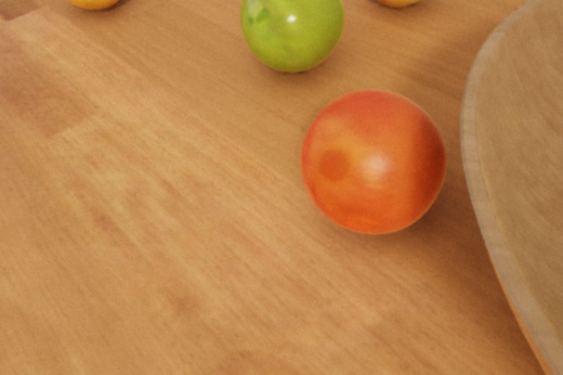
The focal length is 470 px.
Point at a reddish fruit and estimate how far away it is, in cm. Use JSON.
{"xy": [358, 179], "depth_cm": 23.3}
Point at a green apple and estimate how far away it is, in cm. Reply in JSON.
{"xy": [294, 5], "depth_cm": 34.4}
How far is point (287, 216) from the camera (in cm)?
29.5
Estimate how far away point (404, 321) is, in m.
0.243
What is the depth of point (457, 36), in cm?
42.8
